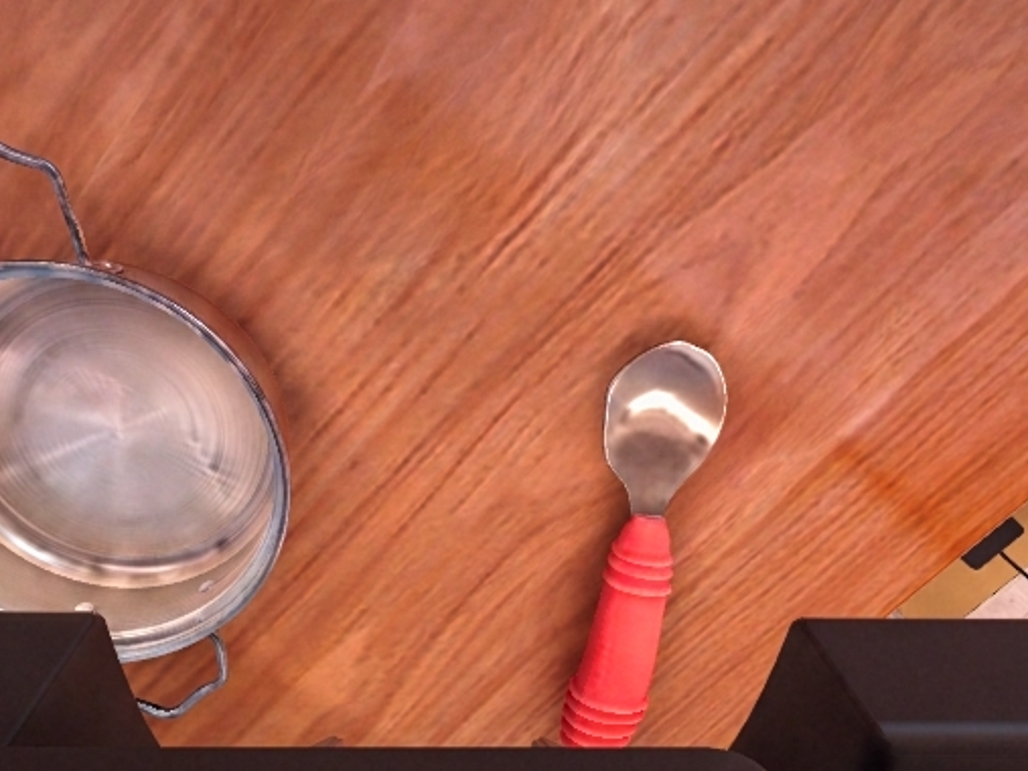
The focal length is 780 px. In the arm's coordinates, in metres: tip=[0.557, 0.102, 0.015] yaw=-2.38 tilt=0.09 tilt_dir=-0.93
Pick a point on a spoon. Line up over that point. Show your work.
Spoon: at (605, 701)
Where the gripper would land: (435, 553)
Error right in the image ~ 0.048 m
Error up in the image ~ -0.036 m
Image right, in the arm's axes = (cos(yaw), sin(yaw)) = (cos(-2.38), sin(-2.38)) = (-0.724, -0.690)
Image up, in the arm's axes = (-sin(yaw), cos(yaw)) = (0.690, -0.724)
Move = error right * image right + error up * image up = 0.048 * (-0.724, -0.690) + (-0.036) * (0.690, -0.724) = (-0.060, -0.007) m
Goal = tip + move = (0.557, 0.102) + (-0.060, -0.007) = (0.497, 0.095) m
Distance to move = sqrt((-0.060)**2 + (-0.007)**2) = 0.060 m
Lined up to begin with (within 0.02 m)? 0.060 >= 0.02, so no
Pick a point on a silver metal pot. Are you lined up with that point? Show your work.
Silver metal pot: at (185, 496)
Where the gripper would land: (435, 553)
Error right in the image ~ -0.067 m
Error up in the image ~ 0.018 m
Image right, in the arm's axes = (cos(yaw), sin(yaw)) = (cos(-2.38), sin(-2.38)) = (-0.724, -0.690)
Image up, in the arm's axes = (-sin(yaw), cos(yaw)) = (0.690, -0.724)
Move = error right * image right + error up * image up = -0.067 * (-0.724, -0.690) + 0.018 * (0.690, -0.724) = (0.061, 0.033) m
Goal = tip + move = (0.557, 0.102) + (0.061, 0.033) = (0.618, 0.135) m
Distance to move = sqrt(0.061**2 + 0.033**2) = 0.069 m
Lined up (within 0.02 m)? 0.069 >= 0.02, so no
